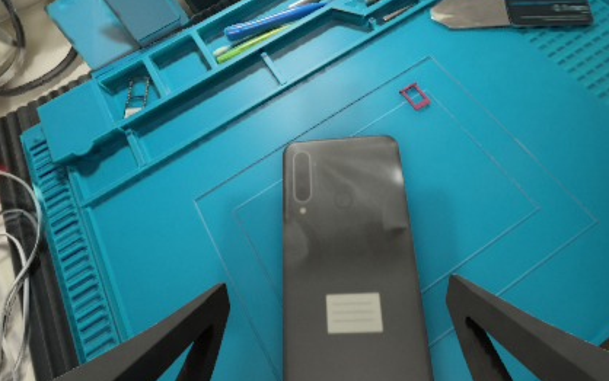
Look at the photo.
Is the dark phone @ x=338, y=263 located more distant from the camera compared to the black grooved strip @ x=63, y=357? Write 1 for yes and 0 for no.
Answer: 0
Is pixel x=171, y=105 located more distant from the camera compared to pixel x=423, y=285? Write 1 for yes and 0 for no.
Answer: 1
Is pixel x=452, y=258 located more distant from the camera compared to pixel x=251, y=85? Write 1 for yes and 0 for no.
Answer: 0
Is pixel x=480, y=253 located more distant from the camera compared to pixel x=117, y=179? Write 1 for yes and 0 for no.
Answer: 0
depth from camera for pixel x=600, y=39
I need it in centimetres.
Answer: About 16.5 centimetres from the camera.
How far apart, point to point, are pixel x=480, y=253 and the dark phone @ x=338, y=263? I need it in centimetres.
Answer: That's roughly 8.1 centimetres.
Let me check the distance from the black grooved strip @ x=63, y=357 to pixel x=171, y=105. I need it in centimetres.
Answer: 17.0 centimetres
